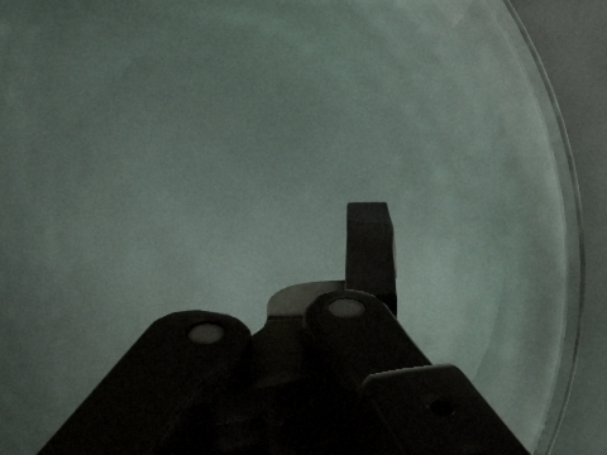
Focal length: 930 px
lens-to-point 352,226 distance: 155 mm
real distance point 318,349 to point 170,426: 23 mm
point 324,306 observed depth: 124 mm
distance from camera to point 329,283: 142 mm
